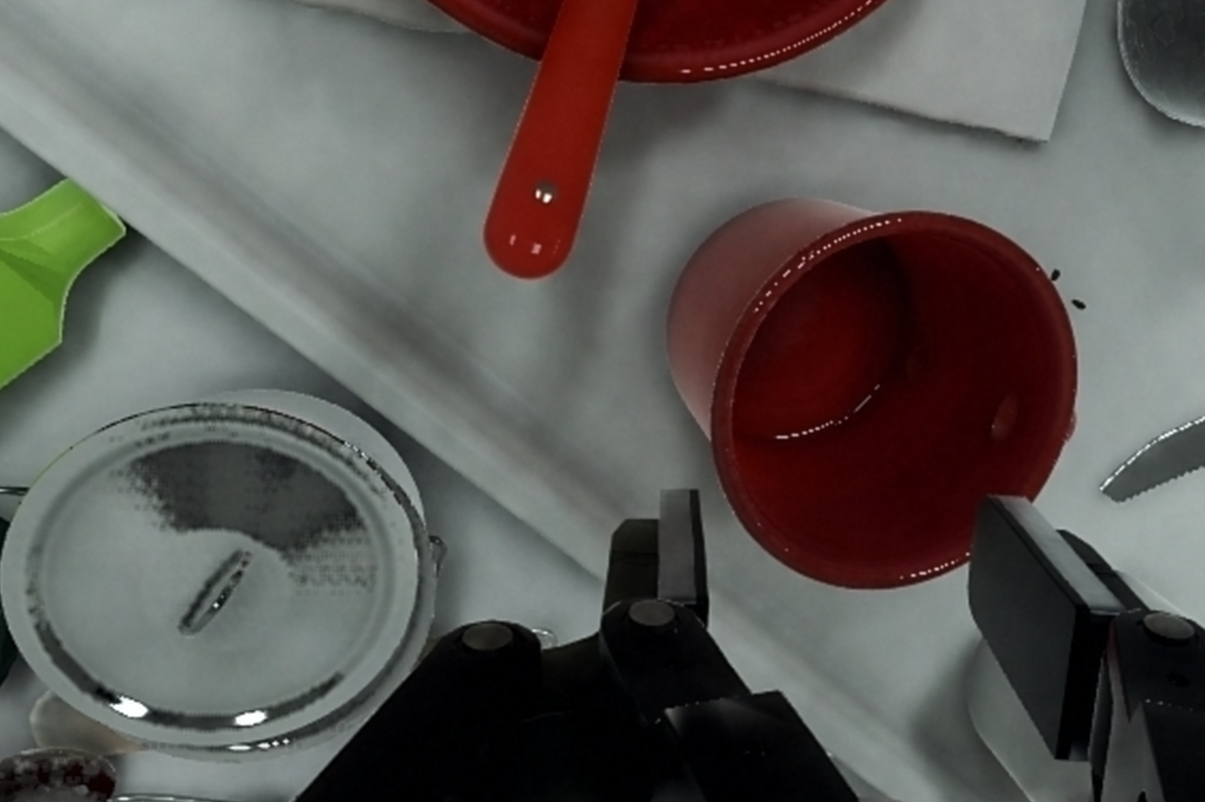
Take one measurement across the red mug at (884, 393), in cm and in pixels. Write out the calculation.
Real size ≈ 9.7 cm
Opposite edges: (681, 393), (1077, 393)
Apparent size = 1077 - 681 = 396 px
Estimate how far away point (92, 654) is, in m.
0.253
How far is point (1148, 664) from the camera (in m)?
0.111
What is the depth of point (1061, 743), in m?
0.128
